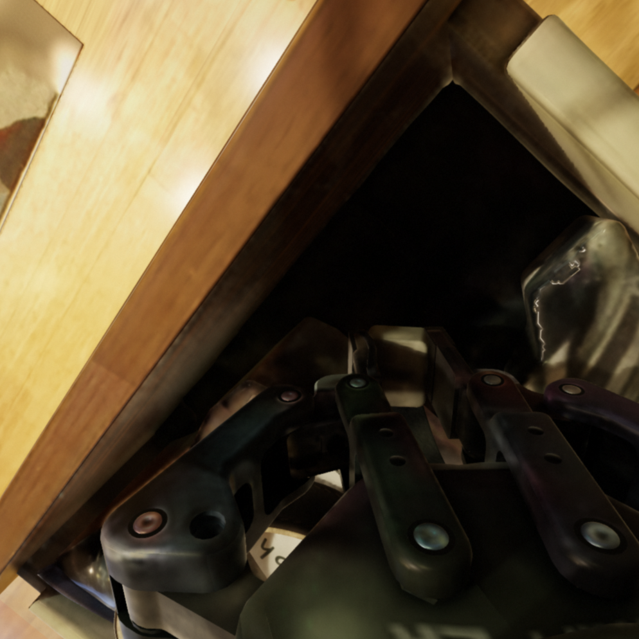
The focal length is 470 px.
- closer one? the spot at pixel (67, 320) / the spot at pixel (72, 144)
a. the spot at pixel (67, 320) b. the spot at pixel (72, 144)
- b
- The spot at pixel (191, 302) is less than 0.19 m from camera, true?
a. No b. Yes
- b
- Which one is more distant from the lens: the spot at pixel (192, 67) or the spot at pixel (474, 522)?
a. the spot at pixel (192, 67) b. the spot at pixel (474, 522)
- a
